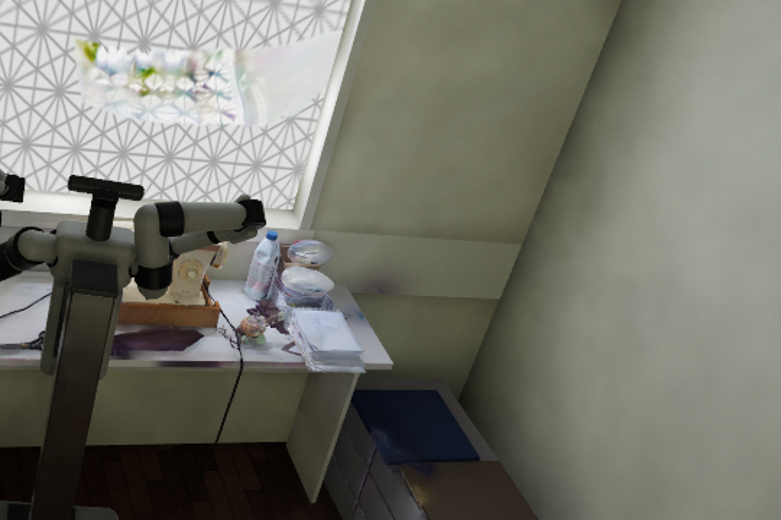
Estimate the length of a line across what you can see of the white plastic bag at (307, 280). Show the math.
Physical size ≈ 18.0 cm
Edge pixels: (282, 274), (333, 287)
Apparent size = √((333 - 282)² + (287 - 274)²) = 53 px
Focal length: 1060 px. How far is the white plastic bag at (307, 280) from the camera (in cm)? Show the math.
Depth = focal length · physical size / apparent size = 1060 · 18.0 / 53 = 360.0 cm
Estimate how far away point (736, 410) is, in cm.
294.0
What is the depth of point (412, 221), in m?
3.70
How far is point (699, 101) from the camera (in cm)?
313.3
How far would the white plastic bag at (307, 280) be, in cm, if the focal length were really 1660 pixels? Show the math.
Depth = focal length · physical size / apparent size = 1660 · 18.0 / 53 = 563.8 cm
